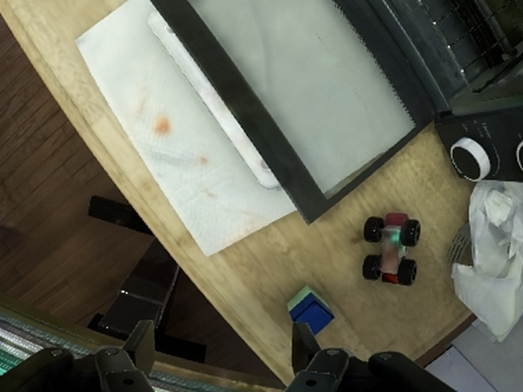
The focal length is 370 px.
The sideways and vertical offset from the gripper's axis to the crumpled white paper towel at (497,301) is 32 cm right and 7 cm down.
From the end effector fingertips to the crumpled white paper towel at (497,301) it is 37 cm.
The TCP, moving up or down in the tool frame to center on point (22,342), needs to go 14 cm down.
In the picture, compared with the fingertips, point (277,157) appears higher.
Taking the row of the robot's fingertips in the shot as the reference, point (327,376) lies below it.
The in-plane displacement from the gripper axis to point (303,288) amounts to 8 cm right and 4 cm down.
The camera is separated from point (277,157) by 31 cm.
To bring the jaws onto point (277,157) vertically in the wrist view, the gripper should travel 10 cm up.
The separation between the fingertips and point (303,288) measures 24 cm.
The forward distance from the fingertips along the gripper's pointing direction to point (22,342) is 25 cm.
